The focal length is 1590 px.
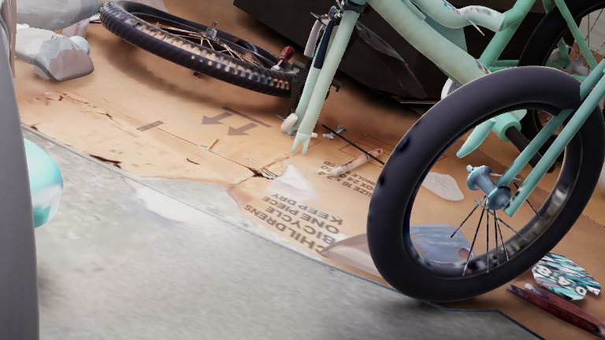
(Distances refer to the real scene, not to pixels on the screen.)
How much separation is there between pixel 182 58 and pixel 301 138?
27.9cm

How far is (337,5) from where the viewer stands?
3.026m

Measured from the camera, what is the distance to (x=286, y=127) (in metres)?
3.004

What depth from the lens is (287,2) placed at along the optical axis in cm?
350.9

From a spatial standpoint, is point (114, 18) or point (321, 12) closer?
point (114, 18)

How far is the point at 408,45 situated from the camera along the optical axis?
10.793ft

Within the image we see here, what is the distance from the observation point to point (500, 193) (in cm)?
234.4

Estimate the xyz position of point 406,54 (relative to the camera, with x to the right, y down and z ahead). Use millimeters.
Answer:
(215, -240, 3296)

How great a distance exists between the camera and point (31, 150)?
2113mm

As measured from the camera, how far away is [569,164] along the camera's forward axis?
242.3 centimetres

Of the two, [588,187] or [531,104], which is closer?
[531,104]

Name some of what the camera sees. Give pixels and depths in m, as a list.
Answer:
- mint bicycle (542, 238): 2.475 m
- small whitish plastic bag (439, 182): 2.978 m
- black bicycle wheel (137, 28): 3.014 m
- translucent plastic bag (68, 59): 2.907 m
- teal patterned plate (566, 291): 2.603 m
- shiny metal rod (344, 168): 2.891 m

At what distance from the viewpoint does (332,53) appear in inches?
112.59

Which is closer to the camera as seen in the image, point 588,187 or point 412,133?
point 412,133

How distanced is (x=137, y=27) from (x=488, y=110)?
3.254ft

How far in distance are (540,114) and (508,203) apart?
143.2 centimetres

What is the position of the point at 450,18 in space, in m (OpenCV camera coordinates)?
(0.275, -0.282, 2.953)

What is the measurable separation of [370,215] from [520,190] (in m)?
0.220
